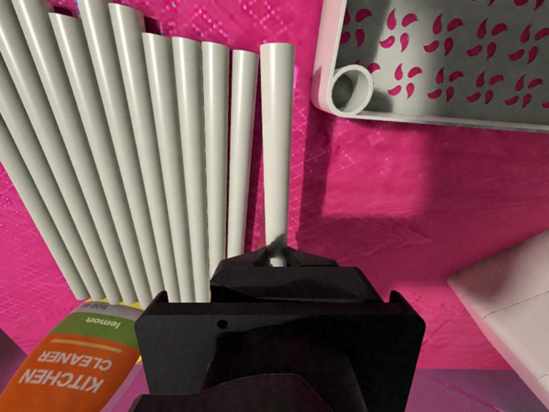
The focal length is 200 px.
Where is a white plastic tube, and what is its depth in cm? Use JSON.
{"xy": [271, 81], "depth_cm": 10.1}
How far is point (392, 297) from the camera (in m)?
0.080
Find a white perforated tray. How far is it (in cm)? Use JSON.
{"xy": [332, 71], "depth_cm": 10.4}
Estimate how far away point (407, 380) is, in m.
0.077
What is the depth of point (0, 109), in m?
0.142
